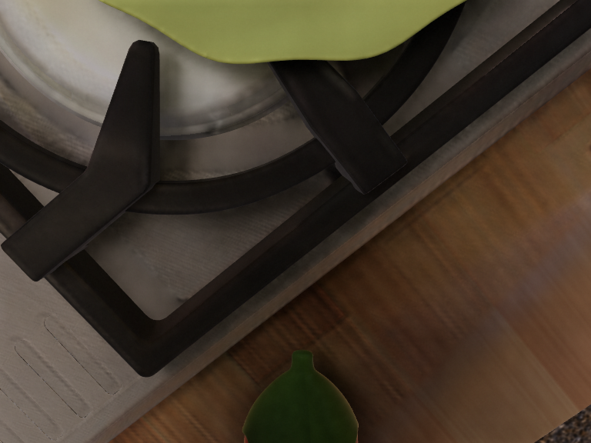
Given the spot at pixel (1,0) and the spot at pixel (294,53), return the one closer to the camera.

spot at pixel (294,53)

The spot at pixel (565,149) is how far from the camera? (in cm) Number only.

14.8

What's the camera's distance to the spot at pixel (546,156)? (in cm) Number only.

14.9

